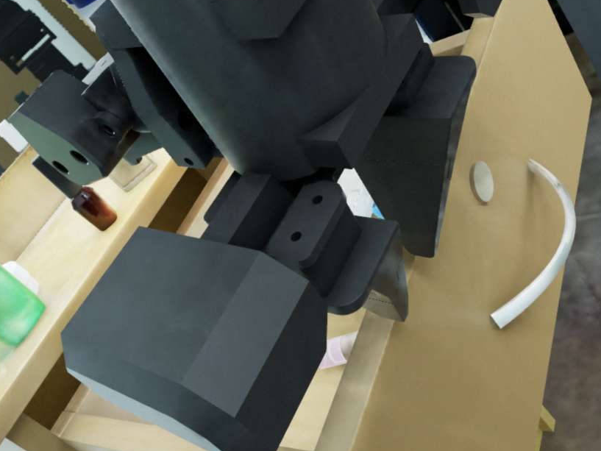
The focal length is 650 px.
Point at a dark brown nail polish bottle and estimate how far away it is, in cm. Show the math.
Pixel: (102, 213)
Edges: (77, 193), (110, 226)
Apparent size = sqrt((110 - 77)^2 + (226 - 193)^2) = 47 px
Physical size: about 3.2 cm
Depth = focal length * physical size / apparent size = 650 * 3.2 / 47 = 44.3 cm
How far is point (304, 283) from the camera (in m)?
0.146
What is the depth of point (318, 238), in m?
0.160
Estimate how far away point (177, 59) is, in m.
0.151
